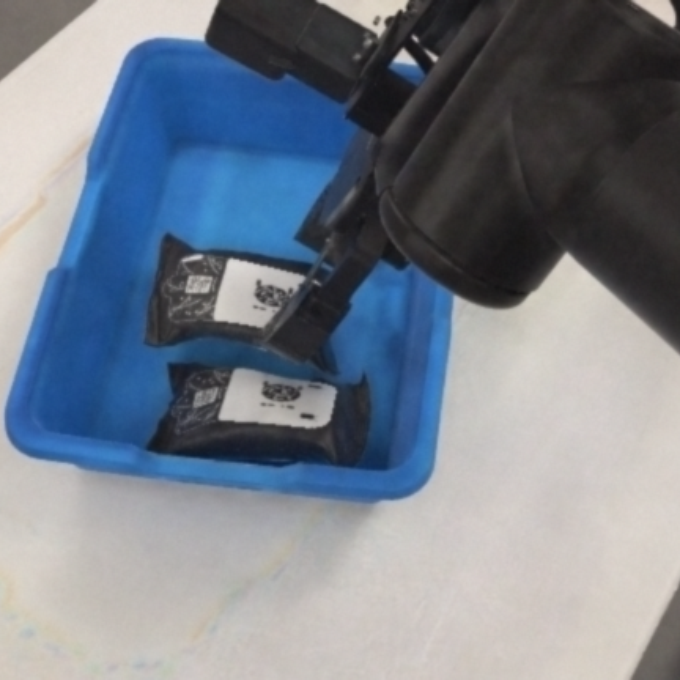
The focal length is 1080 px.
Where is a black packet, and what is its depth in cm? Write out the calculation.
Location: (295, 419)
Endpoints: (167, 406), (371, 419)
Apparent size = √((371 - 167)² + (419 - 406)²) = 204 px
Physical size ≈ 12.3 cm
Distance from the camera = focal length × physical size / apparent size = 1080 × 12.3 / 204 = 65.1 cm
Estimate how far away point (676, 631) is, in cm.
139.2
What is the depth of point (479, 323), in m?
0.728
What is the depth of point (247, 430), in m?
0.616
